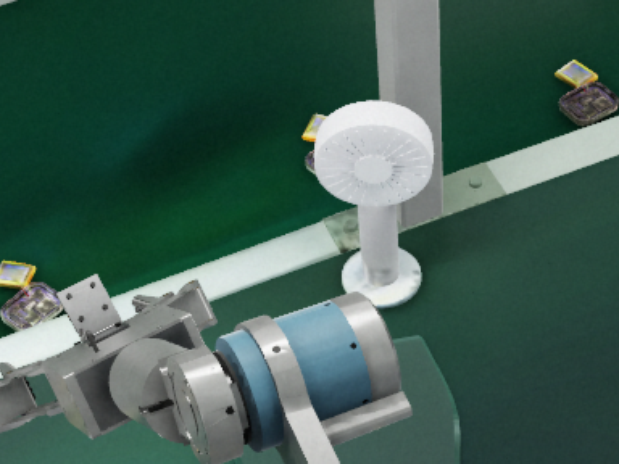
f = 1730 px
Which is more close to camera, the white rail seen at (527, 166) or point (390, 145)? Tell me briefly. Point (390, 145) is in front.
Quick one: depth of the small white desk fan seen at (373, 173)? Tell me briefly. The camera is 4 feet from the small white desk fan seen at (373, 173).
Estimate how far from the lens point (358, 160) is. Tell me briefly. 4 feet from the camera.
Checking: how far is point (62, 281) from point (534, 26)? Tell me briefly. roughly 2 feet
